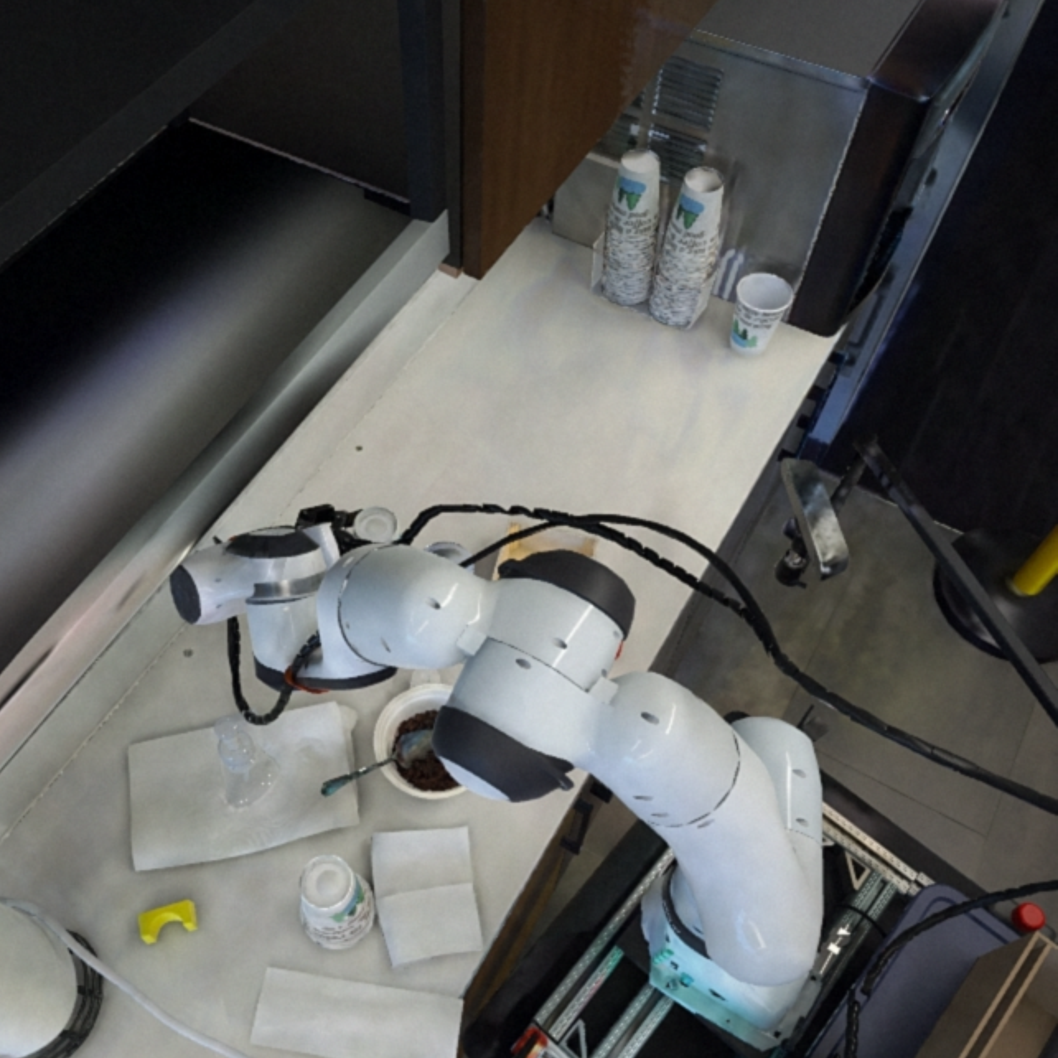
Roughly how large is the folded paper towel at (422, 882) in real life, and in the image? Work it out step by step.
Physical size ≈ 15.4 cm
Opposite edges: (416, 830), (433, 957)
Size in the image = √((433 - 416)² + (957 - 830)²) = 128 px
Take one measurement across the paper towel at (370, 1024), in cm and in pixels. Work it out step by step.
Physical size ≈ 23.5 cm
Opposite edges: (257, 1005), (457, 1039)
Size in the image = √((457 - 257)² + (1039 - 1005)²) = 203 px
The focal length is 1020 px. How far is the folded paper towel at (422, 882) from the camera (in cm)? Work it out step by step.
Depth = focal length × physical size / size in the image = 1020 × 15.4 / 128 = 122.7 cm
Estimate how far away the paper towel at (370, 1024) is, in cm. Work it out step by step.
Depth = focal length × physical size / size in the image = 1020 × 23.5 / 203 = 118.1 cm
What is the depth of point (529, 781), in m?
0.797
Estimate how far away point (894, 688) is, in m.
2.310
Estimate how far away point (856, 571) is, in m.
2.481
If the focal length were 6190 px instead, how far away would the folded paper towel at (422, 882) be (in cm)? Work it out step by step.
Depth = focal length × physical size / size in the image = 6190 × 15.4 / 128 = 744.7 cm
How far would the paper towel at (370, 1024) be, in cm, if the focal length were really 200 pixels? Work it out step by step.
Depth = focal length × physical size / size in the image = 200 × 23.5 / 203 = 23.2 cm
